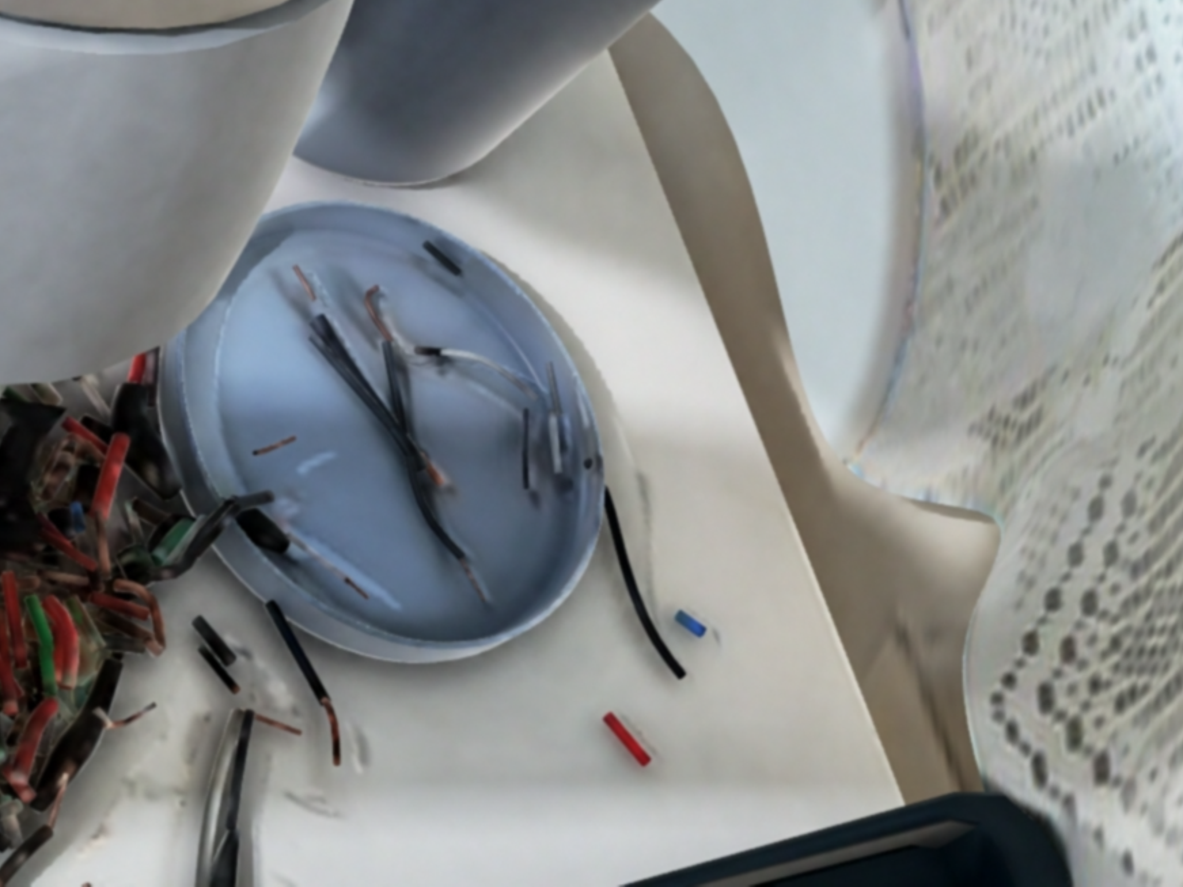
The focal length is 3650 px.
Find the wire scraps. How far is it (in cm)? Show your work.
Position in the image: (165, 480)
Endpoints: (125, 381), (172, 499)
Size in pixels = sqrt((172 - 125)^2 + (499 - 381)^2) = 127 px
Physical size: about 3.5 cm
Distance = focal length * physical size / size in pixels = 3650 * 3.5 / 127 = 100.6 cm
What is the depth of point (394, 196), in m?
1.075
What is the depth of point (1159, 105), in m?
1.020
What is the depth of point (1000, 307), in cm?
108.0
